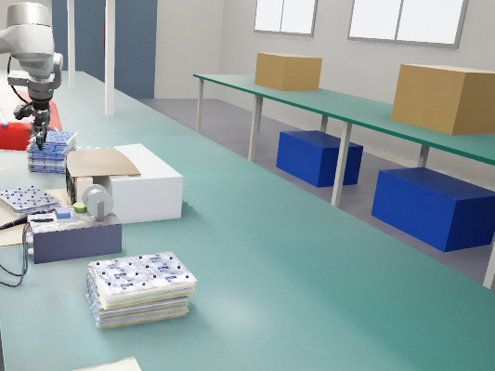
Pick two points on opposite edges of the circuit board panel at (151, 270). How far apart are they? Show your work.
Physical size ≈ 16.6 cm
Edges: (97, 279), (183, 265)
Size in pixels = √((183 − 97)² + (279 − 265)²) = 87 px
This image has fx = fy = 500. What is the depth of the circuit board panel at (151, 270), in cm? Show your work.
Depth = focal length × physical size / size in pixels = 500 × 16.6 / 87 = 95.4 cm
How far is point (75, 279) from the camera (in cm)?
102.7
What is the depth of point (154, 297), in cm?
86.9
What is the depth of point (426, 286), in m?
1.09
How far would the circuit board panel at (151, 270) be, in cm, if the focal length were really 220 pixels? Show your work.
Depth = focal length × physical size / size in pixels = 220 × 16.6 / 87 = 42.0 cm
